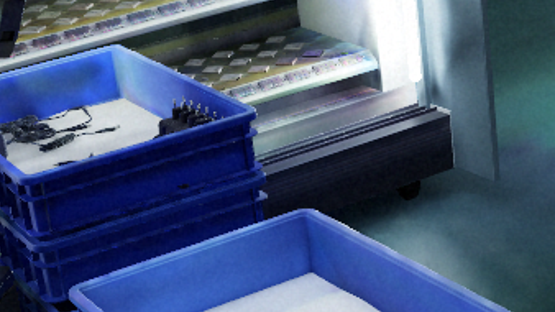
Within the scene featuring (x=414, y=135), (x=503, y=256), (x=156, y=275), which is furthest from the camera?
(x=414, y=135)

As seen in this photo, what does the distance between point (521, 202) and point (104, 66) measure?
1.07 m

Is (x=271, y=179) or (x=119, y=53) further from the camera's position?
(x=271, y=179)

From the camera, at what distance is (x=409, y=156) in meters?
3.37

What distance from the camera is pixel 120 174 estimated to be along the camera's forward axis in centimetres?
232.9

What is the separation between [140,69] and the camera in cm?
282.7

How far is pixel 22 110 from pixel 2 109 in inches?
1.64

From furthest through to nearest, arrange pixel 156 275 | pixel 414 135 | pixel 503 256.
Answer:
1. pixel 414 135
2. pixel 503 256
3. pixel 156 275

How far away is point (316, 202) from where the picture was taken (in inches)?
128.59

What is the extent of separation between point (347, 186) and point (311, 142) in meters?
0.14

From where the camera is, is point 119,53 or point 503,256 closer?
point 119,53

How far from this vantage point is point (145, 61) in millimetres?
2802

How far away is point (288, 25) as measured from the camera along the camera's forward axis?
369.0 centimetres

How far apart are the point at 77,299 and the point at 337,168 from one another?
1274 millimetres

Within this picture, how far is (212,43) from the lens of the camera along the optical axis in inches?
141.24

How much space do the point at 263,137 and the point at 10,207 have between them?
3.380 ft

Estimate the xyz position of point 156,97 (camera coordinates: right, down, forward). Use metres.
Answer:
(-0.234, -0.113, 2.789)

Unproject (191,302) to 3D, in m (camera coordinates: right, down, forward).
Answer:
(-0.134, 0.228, 2.229)

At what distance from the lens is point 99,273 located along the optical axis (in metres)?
2.37

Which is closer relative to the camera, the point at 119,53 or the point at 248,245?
the point at 248,245

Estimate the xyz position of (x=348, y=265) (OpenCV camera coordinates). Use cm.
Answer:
(10.9, 16.7, 221.4)

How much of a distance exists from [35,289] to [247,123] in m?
0.45

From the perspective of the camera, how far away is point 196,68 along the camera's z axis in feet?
11.39
